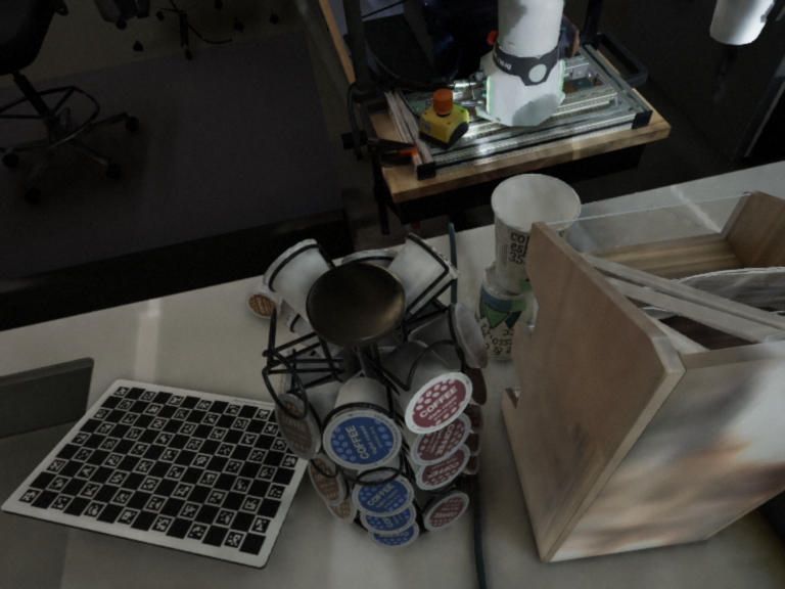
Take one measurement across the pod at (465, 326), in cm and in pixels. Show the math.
Physical span ≈ 4.9 cm
Endpoints: (456, 302), (481, 369)
Apparent span = √((481 − 456)² + (369 − 302)²) = 72 px
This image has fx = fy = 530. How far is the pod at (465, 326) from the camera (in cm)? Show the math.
Distance = focal length × physical span ÷ apparent span = 530 × 4.9 ÷ 72 = 36.1 cm
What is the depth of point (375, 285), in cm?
34.9
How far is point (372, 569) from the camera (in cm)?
55.7
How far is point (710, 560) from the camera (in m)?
0.53
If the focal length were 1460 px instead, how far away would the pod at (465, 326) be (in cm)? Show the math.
Distance = focal length × physical span ÷ apparent span = 1460 × 4.9 ÷ 72 = 99.4 cm
